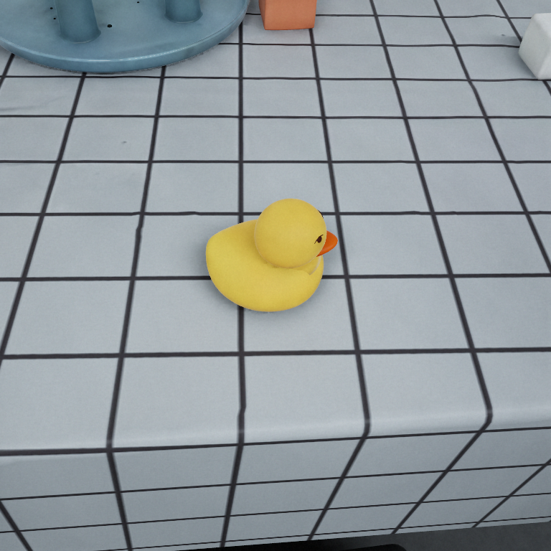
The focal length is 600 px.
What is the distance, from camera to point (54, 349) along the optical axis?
9.41 inches

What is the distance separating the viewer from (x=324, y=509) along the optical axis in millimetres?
288

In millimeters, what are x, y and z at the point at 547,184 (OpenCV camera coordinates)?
(141, -48, 312)

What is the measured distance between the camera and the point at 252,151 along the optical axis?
322 mm

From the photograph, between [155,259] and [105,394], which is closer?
[105,394]

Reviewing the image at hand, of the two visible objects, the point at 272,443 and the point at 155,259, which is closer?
the point at 272,443

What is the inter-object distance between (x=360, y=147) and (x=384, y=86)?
0.205 feet

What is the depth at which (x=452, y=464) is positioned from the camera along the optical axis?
10.22 inches

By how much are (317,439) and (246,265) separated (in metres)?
0.07

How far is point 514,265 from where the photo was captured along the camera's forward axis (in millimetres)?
275

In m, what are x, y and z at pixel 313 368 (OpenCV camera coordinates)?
(0.015, 0.037, 0.237)

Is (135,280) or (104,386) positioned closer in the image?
(104,386)

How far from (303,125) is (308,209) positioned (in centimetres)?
11.9

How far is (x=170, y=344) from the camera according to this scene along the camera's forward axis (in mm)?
242

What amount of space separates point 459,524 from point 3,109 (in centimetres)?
34.4

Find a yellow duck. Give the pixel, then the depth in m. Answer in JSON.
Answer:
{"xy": [283, 265], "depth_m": 0.237}

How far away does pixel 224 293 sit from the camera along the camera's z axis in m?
0.25

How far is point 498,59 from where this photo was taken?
38.8cm
